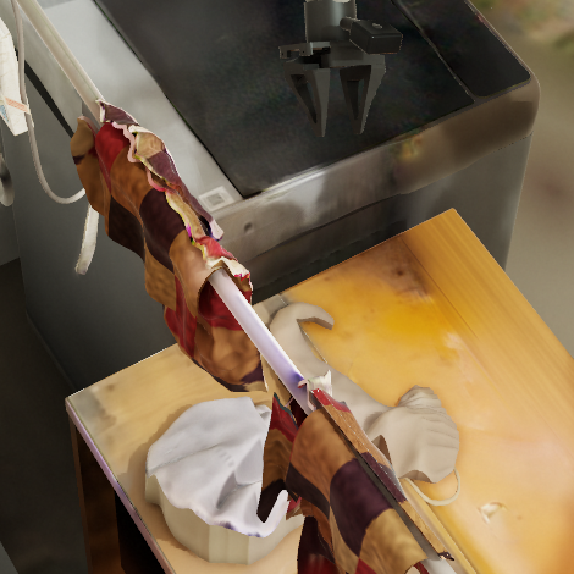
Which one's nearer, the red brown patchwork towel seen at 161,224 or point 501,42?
the red brown patchwork towel seen at 161,224
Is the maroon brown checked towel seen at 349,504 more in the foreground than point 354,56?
yes
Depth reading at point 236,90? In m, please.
2.5 metres
